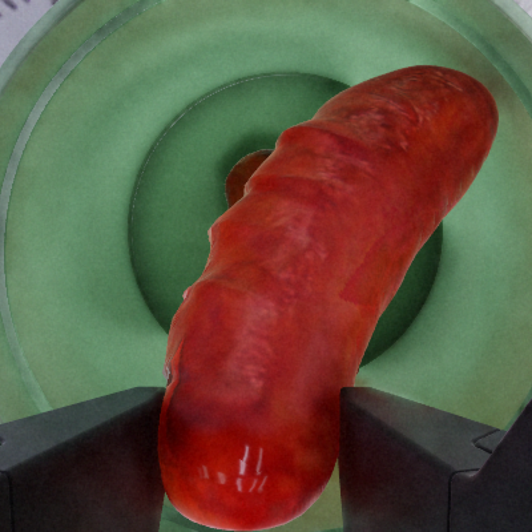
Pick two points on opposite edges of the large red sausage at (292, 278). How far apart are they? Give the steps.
True size ≈ 2.8 cm
Edge pixels: (208, 238), (377, 320)
Size in pixels = √((377 - 208)² + (320 - 238)²) = 188 px
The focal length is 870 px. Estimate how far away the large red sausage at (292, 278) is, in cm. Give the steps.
Depth = focal length × true size / size in pixels = 870 × 2.8 / 188 = 13.0 cm
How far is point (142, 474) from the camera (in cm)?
9.6
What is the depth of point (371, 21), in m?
0.172
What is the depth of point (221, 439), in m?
0.098
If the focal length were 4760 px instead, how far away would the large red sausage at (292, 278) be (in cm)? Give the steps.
Depth = focal length × true size / size in pixels = 4760 × 2.8 / 188 = 70.9 cm
